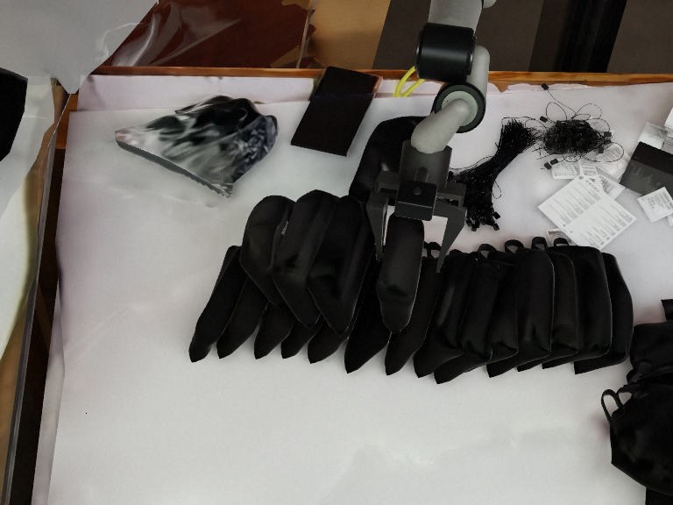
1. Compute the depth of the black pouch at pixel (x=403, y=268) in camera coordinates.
1.53 meters
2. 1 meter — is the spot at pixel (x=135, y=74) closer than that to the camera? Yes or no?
No
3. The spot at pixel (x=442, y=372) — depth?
1.61 meters
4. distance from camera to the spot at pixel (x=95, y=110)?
1.86 meters
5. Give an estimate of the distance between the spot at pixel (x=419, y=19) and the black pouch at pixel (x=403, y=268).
1.57 meters
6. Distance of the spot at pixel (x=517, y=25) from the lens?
3.00 meters
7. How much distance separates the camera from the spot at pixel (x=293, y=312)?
1.56 meters
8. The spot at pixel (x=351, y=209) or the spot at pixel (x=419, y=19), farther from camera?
The spot at pixel (x=419, y=19)
